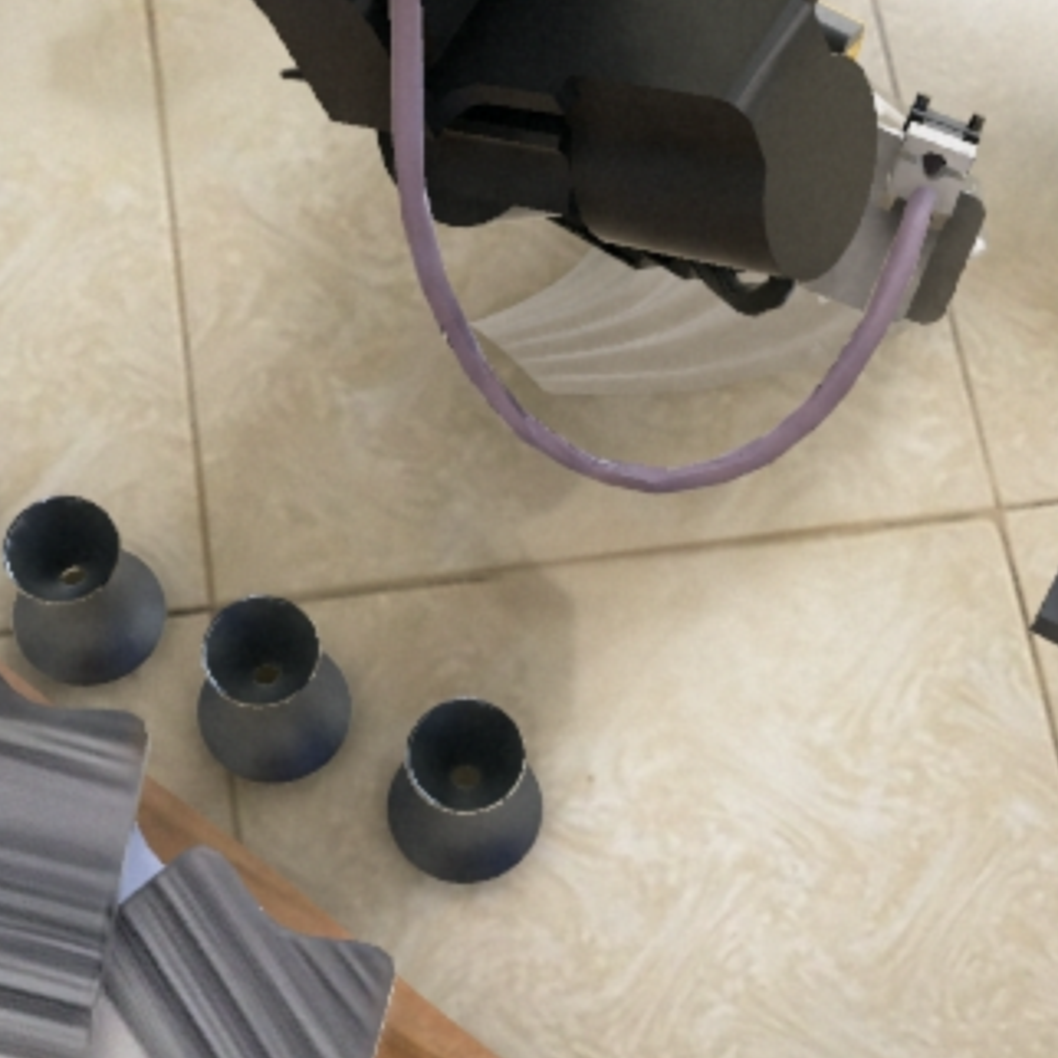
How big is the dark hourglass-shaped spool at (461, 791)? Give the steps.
Actual size ≈ 5.2 cm
Edges: (388, 791), (541, 791)
Apparent size = 541 - 388 = 153 px
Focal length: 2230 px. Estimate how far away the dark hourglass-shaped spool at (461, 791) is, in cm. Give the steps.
Distance = focal length * actual size / apparent size = 2230 * 5.2 / 153 = 75.8 cm
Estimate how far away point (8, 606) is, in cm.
78.7
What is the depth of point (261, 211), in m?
0.852
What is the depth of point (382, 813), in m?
0.765
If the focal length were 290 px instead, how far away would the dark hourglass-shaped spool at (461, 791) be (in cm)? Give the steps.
Distance = focal length * actual size / apparent size = 290 * 5.2 / 153 = 9.9 cm
